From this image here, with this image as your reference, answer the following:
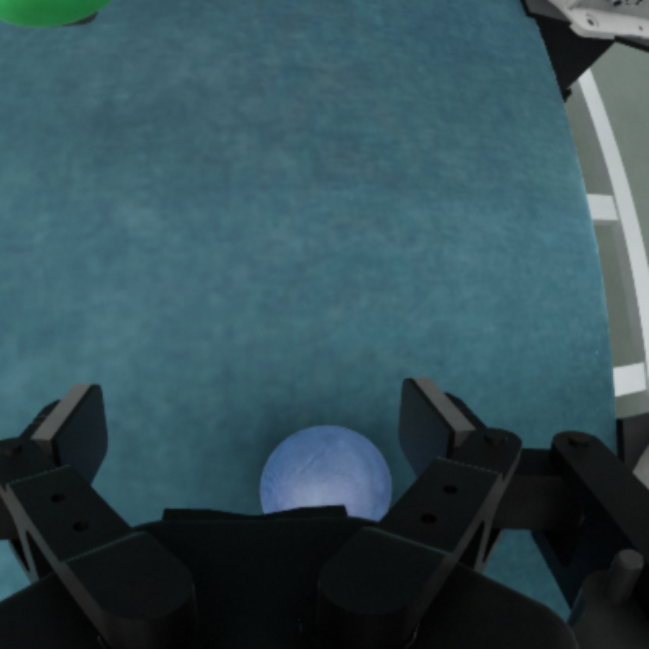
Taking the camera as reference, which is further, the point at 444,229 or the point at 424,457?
the point at 444,229

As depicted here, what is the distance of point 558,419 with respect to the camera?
0.309 metres

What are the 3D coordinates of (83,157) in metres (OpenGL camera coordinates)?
(-0.141, 0.098, -0.271)

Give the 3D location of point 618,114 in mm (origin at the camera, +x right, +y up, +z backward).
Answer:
(927, 616, -1338)

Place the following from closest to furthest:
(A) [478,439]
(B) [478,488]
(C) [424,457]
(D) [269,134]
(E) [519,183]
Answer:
(B) [478,488], (A) [478,439], (C) [424,457], (D) [269,134], (E) [519,183]

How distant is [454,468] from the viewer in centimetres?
8.5

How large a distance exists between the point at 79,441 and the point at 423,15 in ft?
1.226

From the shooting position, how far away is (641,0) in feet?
1.203

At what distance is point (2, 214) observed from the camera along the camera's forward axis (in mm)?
255

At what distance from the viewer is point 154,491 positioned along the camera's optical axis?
25.2cm

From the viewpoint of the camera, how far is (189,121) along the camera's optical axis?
0.288 metres

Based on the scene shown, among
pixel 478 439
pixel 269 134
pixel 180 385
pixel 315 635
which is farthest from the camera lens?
pixel 269 134

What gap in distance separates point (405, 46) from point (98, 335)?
0.928ft

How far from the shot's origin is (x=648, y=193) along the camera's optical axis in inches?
51.45

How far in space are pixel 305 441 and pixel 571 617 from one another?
0.167 meters

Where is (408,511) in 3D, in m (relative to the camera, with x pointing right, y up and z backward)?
(0.013, -0.028, -0.074)

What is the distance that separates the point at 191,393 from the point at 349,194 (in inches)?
5.78

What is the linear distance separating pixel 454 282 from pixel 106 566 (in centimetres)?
27.9

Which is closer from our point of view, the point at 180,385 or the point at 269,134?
the point at 180,385

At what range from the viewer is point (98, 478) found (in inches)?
9.71

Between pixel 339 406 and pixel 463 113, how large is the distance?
8.49 inches

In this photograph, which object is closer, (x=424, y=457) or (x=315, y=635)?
(x=315, y=635)

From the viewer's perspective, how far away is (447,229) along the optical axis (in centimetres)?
31.2
